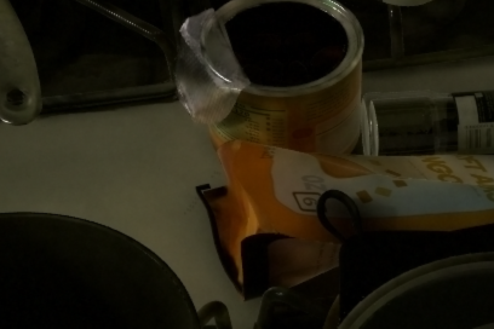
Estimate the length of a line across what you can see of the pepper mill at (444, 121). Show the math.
Physical size ≈ 3.3 cm
Edge pixels: (444, 93), (446, 154)
Apparent size = √((446 - 444)² + (154 - 93)²) = 61 px
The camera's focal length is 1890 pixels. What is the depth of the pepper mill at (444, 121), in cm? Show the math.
Distance from the camera = focal length · physical size / apparent size = 1890 · 3.3 / 61 = 102.2 cm
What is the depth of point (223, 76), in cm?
96.1
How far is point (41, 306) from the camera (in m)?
0.832
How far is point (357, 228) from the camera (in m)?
0.880
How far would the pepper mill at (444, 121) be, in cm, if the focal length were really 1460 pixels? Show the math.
Distance from the camera = focal length · physical size / apparent size = 1460 · 3.3 / 61 = 79.0 cm
